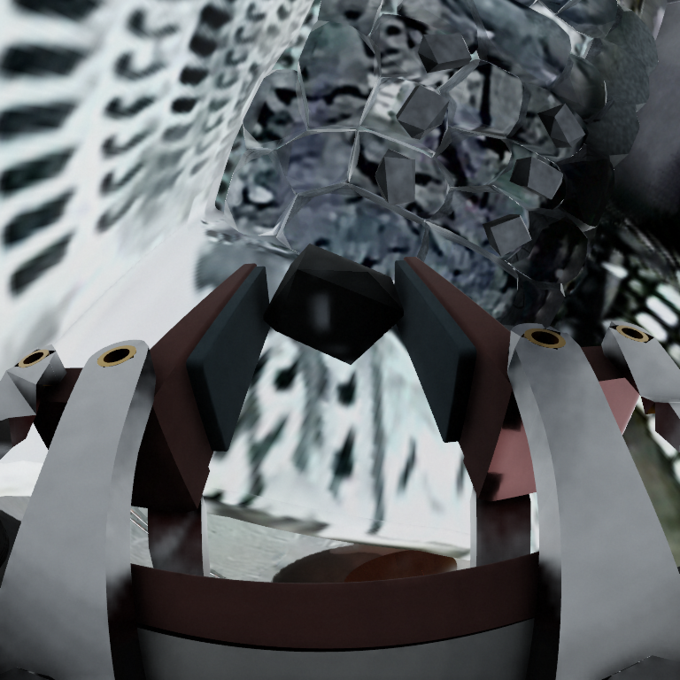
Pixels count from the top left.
The scene depth at the surface at (171,531) is 5 cm.
The z-distance from the camera to the surface at (384,407) is 17 cm.
By my estimate, the surface at (634,424) is 18 cm from the camera.
Along the viewing axis, the surface at (176,36) lies beyond the surface at (3,221) by 3 cm.
Looking through the camera, the surface at (74,50) is about 5 cm away.
Measured from the camera, the surface at (462,54) is 17 cm away.
As the crow flies, the surface at (176,36) to the surface at (74,50) is 5 cm.
